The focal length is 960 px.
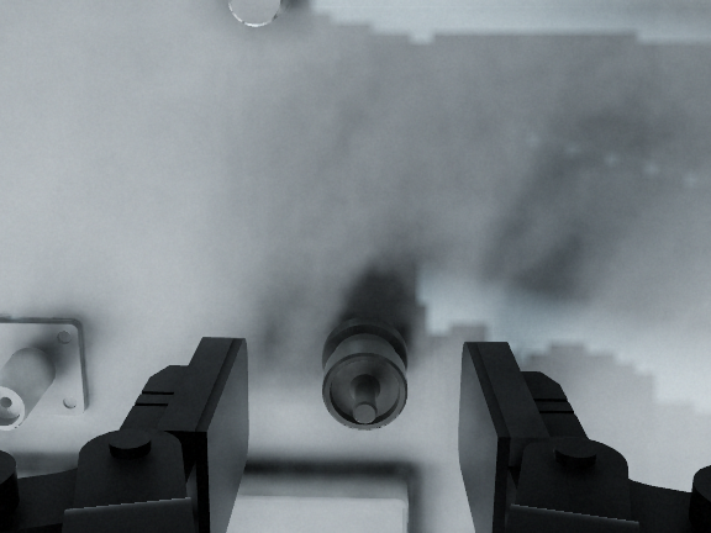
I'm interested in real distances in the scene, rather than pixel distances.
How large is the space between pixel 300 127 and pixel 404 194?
0.020 m

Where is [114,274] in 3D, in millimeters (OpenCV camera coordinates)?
(-41, 1, 163)

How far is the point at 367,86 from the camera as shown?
0.503 ft

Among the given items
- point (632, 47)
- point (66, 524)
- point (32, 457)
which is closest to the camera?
point (66, 524)

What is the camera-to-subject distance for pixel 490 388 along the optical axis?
13.6 centimetres

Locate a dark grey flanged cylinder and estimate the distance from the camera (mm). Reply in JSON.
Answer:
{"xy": [362, 364], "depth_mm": 153}

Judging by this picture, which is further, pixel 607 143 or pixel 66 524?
pixel 607 143

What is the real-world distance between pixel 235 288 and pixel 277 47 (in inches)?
1.61

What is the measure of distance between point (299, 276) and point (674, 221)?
0.063 m

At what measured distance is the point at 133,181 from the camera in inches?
6.23

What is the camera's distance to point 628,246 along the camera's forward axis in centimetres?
16.1

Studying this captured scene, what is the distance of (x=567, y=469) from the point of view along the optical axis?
111 millimetres

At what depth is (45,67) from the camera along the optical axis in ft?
0.501

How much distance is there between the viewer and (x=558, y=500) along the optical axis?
105mm

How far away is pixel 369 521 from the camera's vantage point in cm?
16.8

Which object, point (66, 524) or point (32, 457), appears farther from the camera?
point (32, 457)

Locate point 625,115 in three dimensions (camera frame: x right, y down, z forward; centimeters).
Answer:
(4.3, -2.4, 15.4)
